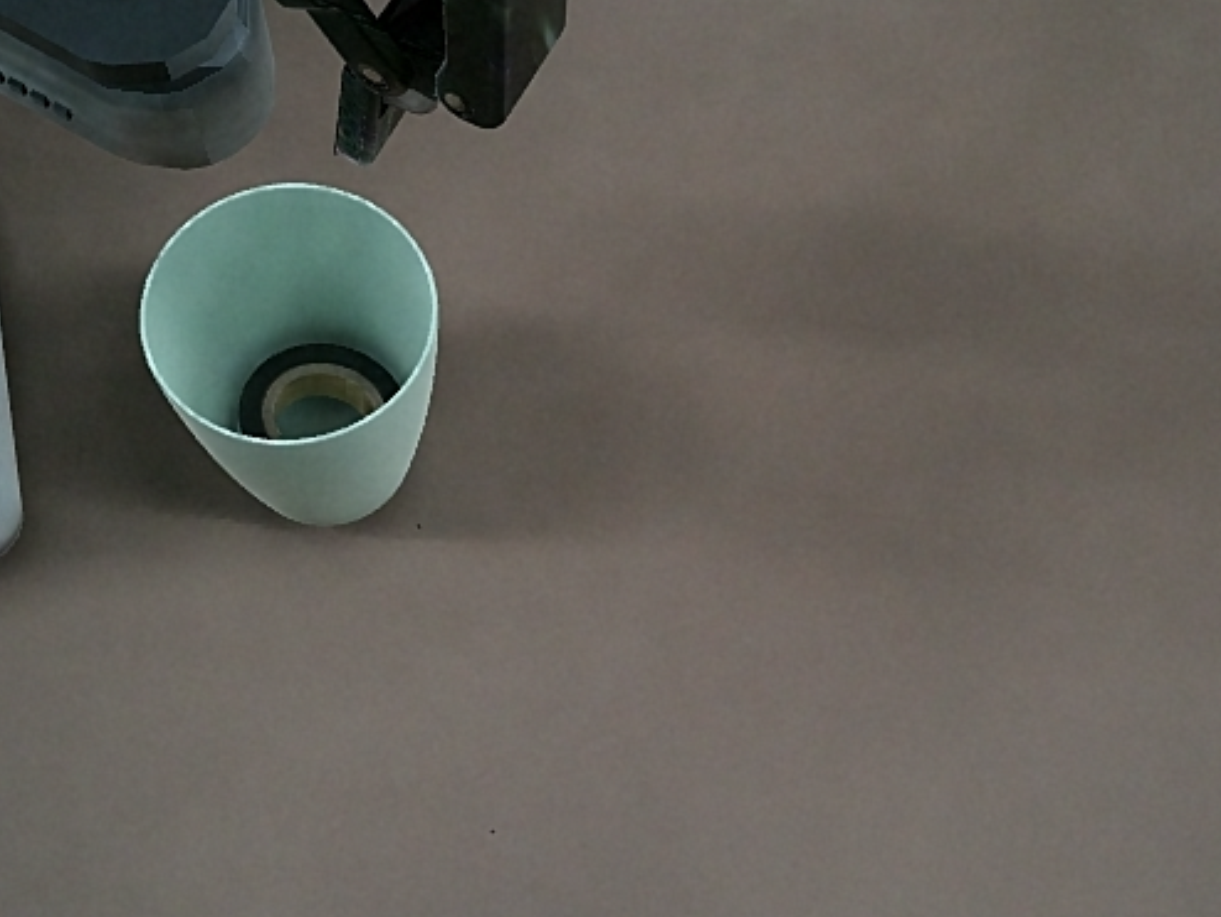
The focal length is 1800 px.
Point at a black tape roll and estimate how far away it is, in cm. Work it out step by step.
Position in the image: (280, 381)
Edge pixels: (240, 405), (382, 367)
Size in the image = sqrt((382 - 240)**2 + (405 - 367)**2) = 147 px
True size ~ 4.6 cm
Distance = focal length * true size / size in the image = 1800 * 4.6 / 147 = 56.3 cm
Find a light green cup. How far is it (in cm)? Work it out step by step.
Position in the image: (362, 273)
Edge pixels: (187, 222), (415, 449)
Size in the image = sqrt((415 - 187)**2 + (449 - 222)**2) = 322 px
True size ~ 9.2 cm
Distance = focal length * true size / size in the image = 1800 * 9.2 / 322 = 51.4 cm
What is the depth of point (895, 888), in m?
0.56
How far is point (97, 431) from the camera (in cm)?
59.2
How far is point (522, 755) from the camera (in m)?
0.57
